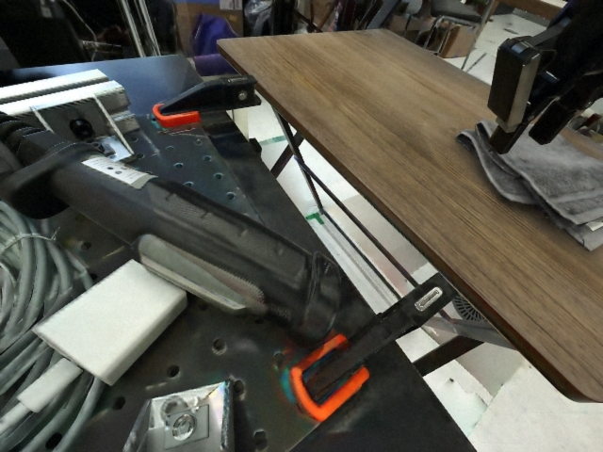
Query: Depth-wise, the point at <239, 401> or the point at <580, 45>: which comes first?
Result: point at <239, 401>
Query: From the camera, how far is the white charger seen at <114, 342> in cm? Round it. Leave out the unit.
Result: 11
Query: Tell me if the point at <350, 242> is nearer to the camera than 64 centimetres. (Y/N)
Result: N
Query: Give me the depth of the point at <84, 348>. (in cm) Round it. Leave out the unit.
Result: 10
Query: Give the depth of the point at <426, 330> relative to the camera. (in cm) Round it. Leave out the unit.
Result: 90
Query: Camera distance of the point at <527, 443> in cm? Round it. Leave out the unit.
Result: 74
